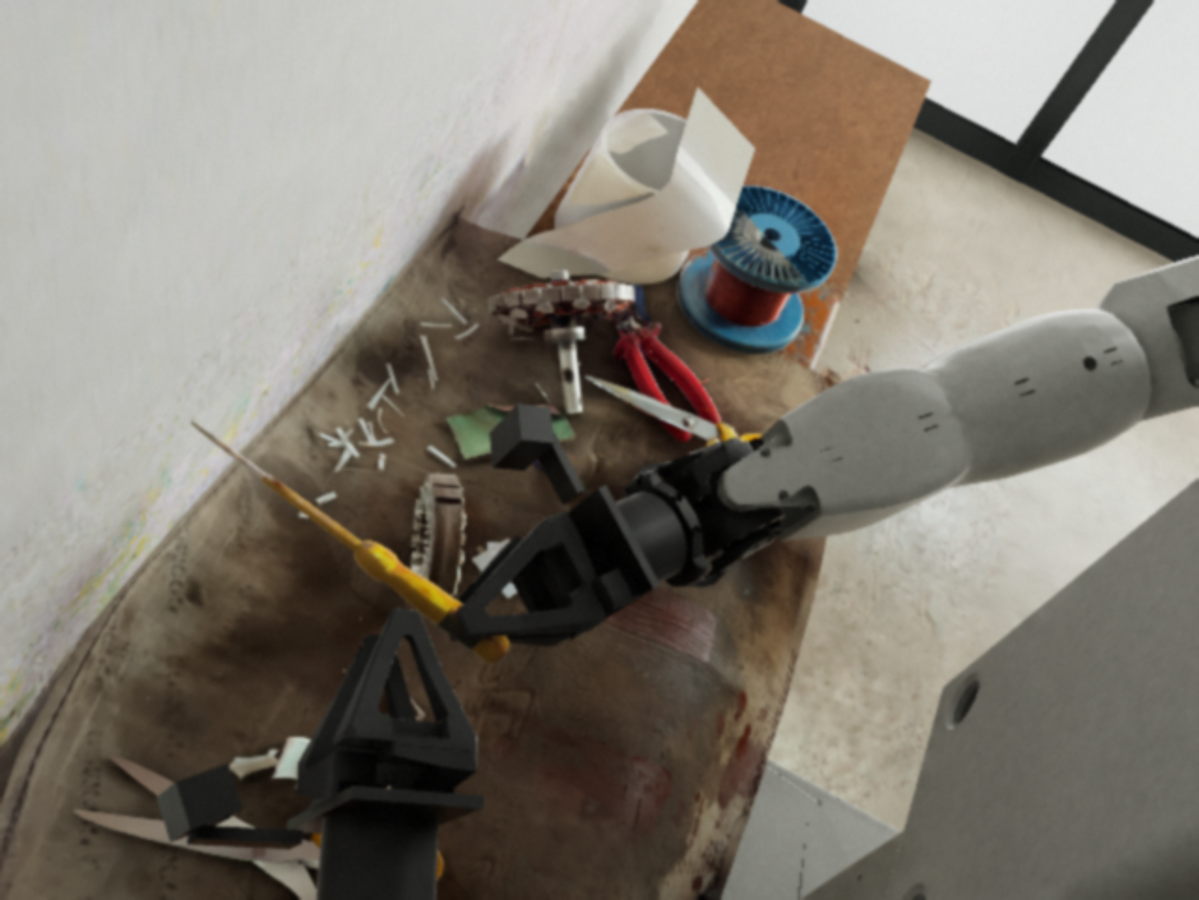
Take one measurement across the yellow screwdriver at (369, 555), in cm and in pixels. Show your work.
Physical size ≈ 20.9 cm
Edges: (193, 422), (504, 656)
Apparent size = √((504 − 193)² + (656 − 422)²) = 389 px
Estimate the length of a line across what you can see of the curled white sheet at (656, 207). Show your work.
Physical size ≈ 20.3 cm
Edges: (578, 275), (741, 135)
Apparent size = √((741 − 578)² + (275 − 135)²) = 215 px
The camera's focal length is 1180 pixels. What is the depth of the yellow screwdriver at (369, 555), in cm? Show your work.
Depth = focal length × physical size / apparent size = 1180 × 20.9 / 389 = 63.4 cm
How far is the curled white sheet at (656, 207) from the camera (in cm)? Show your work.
Depth = focal length × physical size / apparent size = 1180 × 20.3 / 215 = 111.4 cm
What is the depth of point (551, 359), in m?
1.046
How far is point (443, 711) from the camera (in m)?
0.586
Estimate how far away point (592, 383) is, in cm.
104.2
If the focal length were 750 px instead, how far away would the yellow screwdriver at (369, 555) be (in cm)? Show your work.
Depth = focal length × physical size / apparent size = 750 × 20.9 / 389 = 40.3 cm
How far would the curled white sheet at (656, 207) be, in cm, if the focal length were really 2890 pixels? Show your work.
Depth = focal length × physical size / apparent size = 2890 × 20.3 / 215 = 272.9 cm
